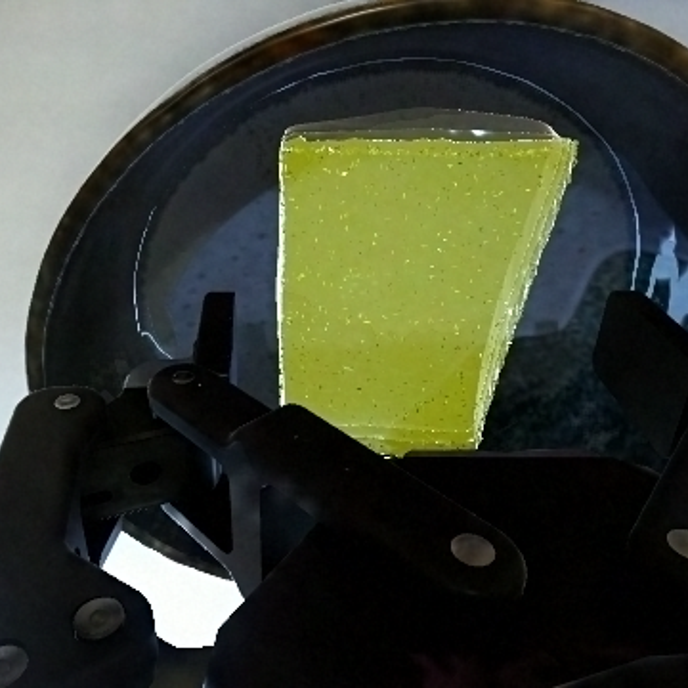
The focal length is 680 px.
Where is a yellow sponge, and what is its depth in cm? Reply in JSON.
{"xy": [421, 224], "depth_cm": 17.1}
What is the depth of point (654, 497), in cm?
8.3
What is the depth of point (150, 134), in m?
0.124
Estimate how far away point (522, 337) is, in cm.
22.4
